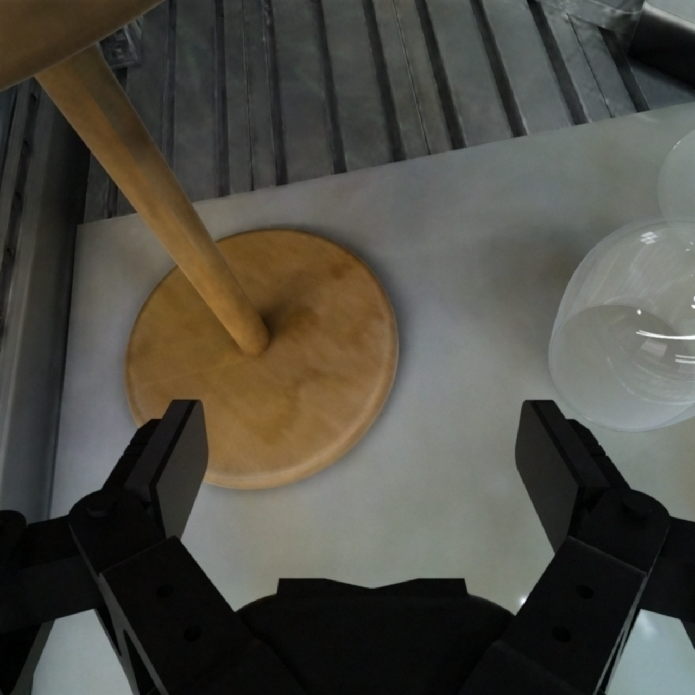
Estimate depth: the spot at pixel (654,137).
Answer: approximately 339 mm
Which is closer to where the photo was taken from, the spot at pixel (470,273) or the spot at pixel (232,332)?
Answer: the spot at pixel (232,332)
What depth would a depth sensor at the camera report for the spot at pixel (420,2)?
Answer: approximately 434 mm
